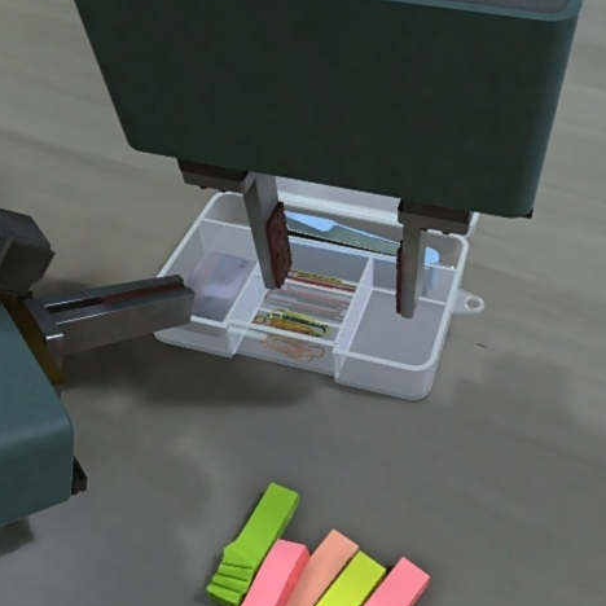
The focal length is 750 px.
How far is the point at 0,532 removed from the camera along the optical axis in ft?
1.025

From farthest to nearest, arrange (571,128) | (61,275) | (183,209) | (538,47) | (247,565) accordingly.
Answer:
1. (571,128)
2. (183,209)
3. (61,275)
4. (247,565)
5. (538,47)

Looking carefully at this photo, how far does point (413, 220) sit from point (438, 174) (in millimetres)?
27

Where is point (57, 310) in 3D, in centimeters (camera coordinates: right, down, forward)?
(-10.1, 0.3, 32.2)

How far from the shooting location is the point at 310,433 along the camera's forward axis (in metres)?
0.337

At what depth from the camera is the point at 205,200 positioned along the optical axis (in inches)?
18.04

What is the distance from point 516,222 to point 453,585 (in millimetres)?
225

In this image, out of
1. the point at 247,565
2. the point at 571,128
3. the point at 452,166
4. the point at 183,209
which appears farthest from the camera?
the point at 571,128

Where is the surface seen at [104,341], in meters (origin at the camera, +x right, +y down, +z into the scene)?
(-0.084, 0.016, 0.331)

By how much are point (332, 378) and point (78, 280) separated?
15.3cm

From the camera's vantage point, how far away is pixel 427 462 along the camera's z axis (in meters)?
0.323

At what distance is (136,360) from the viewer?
1.222 feet

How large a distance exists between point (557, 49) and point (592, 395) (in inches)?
7.73

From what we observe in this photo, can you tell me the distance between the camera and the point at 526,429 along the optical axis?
1.088 ft

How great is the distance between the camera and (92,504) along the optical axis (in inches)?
12.55

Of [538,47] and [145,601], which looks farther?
[145,601]

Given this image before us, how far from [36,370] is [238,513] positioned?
3.96 inches

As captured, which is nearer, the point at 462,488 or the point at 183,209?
the point at 462,488

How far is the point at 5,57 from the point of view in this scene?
0.589 m

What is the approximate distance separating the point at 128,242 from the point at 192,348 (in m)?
0.092

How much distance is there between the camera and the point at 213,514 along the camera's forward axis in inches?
12.28

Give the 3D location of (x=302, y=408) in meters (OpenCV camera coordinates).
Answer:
(0.000, 0.049, 0.347)

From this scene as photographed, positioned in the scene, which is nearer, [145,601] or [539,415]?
[145,601]
